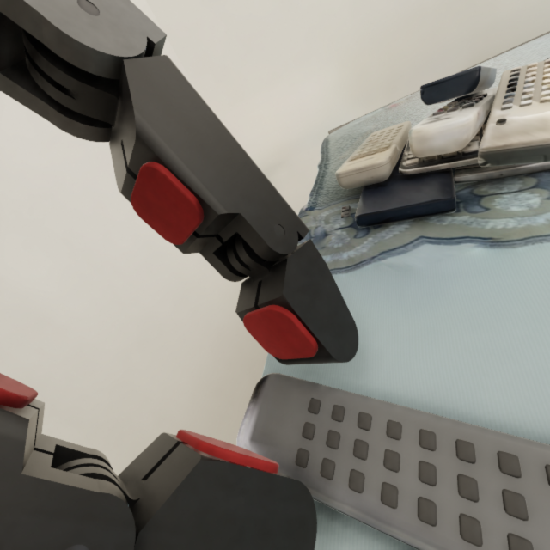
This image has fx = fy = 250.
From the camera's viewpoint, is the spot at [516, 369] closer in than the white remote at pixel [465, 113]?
Yes.

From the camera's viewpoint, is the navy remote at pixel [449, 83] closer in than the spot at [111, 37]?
No.

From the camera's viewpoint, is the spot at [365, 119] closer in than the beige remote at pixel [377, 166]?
No.

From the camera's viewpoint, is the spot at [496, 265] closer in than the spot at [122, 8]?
No.

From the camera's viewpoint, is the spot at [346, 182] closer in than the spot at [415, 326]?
No.

